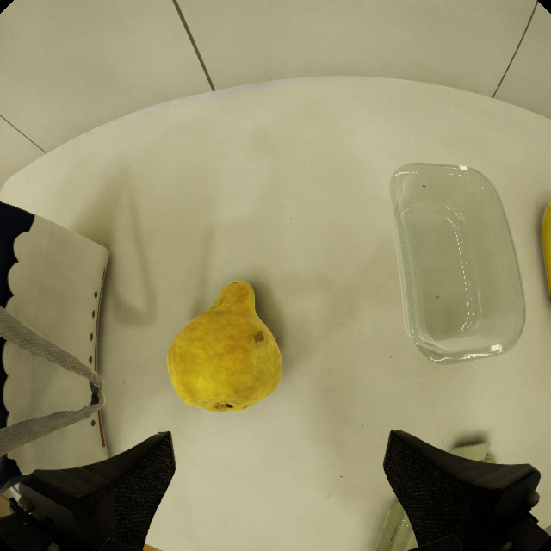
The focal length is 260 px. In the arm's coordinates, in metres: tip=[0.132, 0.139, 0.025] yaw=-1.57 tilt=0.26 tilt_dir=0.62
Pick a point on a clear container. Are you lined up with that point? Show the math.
Clear container: at (444, 318)
Going straight down, the gripper lands at: (294, 411)
Gap right in the image ≈ 0.120 m
Gap up in the image ≈ 0.066 m
Image right, in the arm's axes = (cos(yaw), sin(yaw)) = (cos(-1.57), sin(-1.57)) = (0.001, -1.000)
Image up, in the arm's axes = (-sin(yaw), cos(yaw)) = (1.000, 0.001)
Move = gap right · image right + gap up · image up = 0.120 · (0.001, -1.000) + 0.066 · (1.000, 0.001) = (0.066, -0.120) m
New position = tip + move = (0.132, 0.139) + (0.066, -0.120) = (0.198, 0.019) m
Length of the move = √(0.066² + (-0.120)²) = 0.137 m
Lined up (within 0.02 m)? 0.137 ≥ 0.02, so no
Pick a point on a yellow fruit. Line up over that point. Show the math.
Yellow fruit: at (203, 351)
Going straight down, the gripper lands at: (294, 411)
Gap right in the image ≈ -0.045 m
Gap up in the image ≈ 0.049 m
Image right, in the arm's axes = (cos(yaw), sin(yaw)) = (cos(-1.57), sin(-1.57)) = (0.001, -1.000)
Image up, in the arm's axes = (-sin(yaw), cos(yaw)) = (1.000, 0.001)
Move = gap right · image right + gap up · image up = -0.045 · (0.001, -1.000) + 0.049 · (1.000, 0.001) = (0.049, 0.045) m
New position = tip + move = (0.132, 0.139) + (0.049, 0.045) = (0.181, 0.184) m
Length of the move = √(0.049² + 0.045²) = 0.067 m
Lined up already (within 0.02 m)? 0.067 ≥ 0.02, so no
